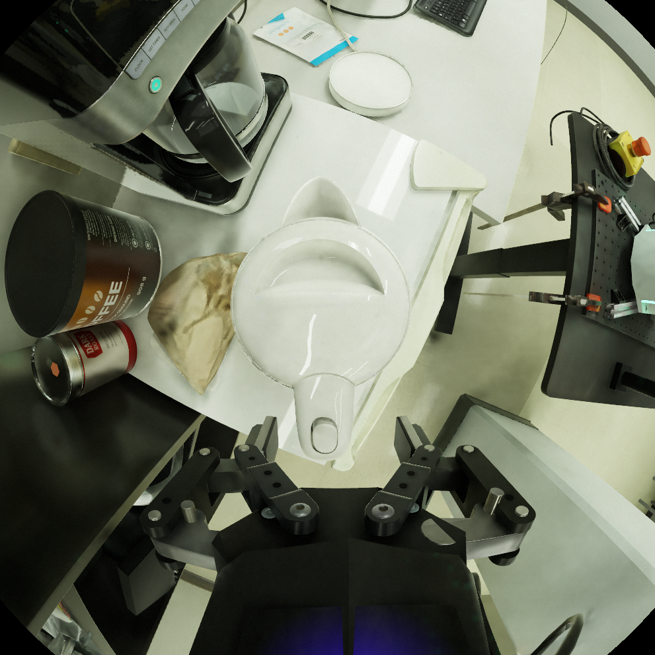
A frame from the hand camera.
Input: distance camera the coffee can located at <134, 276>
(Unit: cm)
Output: The camera is 30.2 centimeters from the coffee can located at <134, 276>.
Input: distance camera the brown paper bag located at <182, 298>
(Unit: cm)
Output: The camera is 30.0 centimeters from the brown paper bag located at <182, 298>.
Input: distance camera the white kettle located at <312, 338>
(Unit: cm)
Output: The camera is 15.8 centimeters from the white kettle located at <312, 338>.
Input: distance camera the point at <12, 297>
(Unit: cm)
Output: The camera is 20.1 centimeters from the point at <12, 297>.
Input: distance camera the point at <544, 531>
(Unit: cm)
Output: The camera is 52.1 centimeters from the point at <544, 531>.
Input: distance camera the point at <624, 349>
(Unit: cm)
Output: The camera is 41.1 centimeters from the point at <624, 349>.
